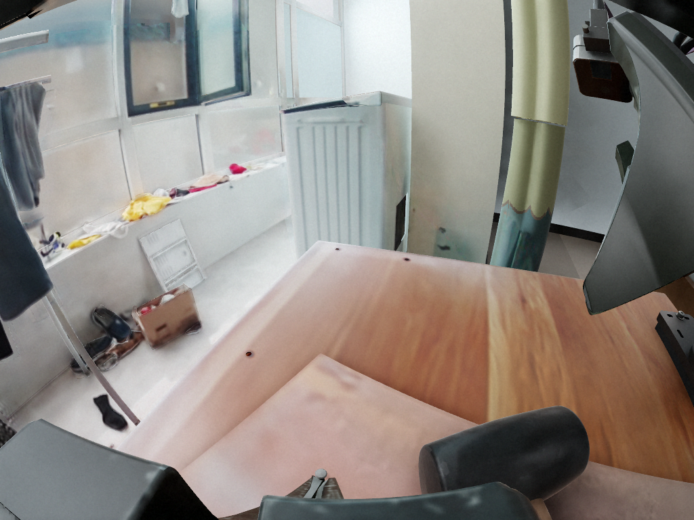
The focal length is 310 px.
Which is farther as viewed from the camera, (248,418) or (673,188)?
(248,418)

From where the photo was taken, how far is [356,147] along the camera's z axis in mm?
1171

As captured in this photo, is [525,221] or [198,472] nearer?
[198,472]

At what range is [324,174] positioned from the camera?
1.276m

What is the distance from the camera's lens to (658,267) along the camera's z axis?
0.066 meters

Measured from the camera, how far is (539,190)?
2.460ft

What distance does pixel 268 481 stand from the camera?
0.141 m

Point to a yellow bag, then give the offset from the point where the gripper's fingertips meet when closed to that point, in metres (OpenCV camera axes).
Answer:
(141, 203), offset (-1.137, -0.403, 1.343)

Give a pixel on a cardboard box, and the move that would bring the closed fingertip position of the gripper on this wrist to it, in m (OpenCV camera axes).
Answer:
(158, 311), offset (-0.836, 0.146, 1.092)

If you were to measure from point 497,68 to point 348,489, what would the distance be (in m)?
1.436

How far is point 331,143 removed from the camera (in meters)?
1.200

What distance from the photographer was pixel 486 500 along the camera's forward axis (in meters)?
0.016

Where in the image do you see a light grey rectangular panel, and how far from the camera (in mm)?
(164,242), 1501 mm

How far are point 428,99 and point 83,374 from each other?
6.640 feet

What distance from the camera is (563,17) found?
1.637 feet

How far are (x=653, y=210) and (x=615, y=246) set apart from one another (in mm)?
20

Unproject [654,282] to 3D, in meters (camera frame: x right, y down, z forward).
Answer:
(0.103, 0.008, 0.067)

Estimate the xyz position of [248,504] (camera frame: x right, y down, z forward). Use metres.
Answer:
(-0.054, 0.135, 0.126)

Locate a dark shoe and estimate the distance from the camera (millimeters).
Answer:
[111,323], 1149 millimeters

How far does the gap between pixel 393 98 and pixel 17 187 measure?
151.4 centimetres

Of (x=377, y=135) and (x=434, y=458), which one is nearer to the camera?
(x=434, y=458)
